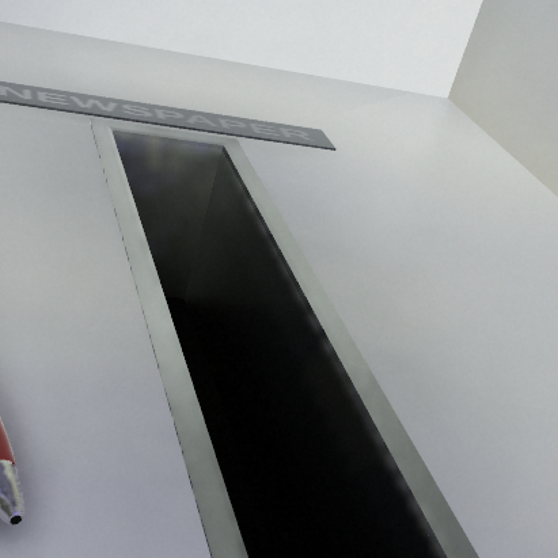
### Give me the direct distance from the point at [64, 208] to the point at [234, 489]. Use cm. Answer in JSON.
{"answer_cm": 36.2}

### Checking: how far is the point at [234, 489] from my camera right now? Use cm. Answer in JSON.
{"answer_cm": 66.9}

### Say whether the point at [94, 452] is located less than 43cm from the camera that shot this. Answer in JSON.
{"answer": true}

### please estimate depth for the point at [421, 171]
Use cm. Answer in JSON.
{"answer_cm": 49.1}

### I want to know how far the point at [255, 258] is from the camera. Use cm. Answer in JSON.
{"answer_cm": 39.4}

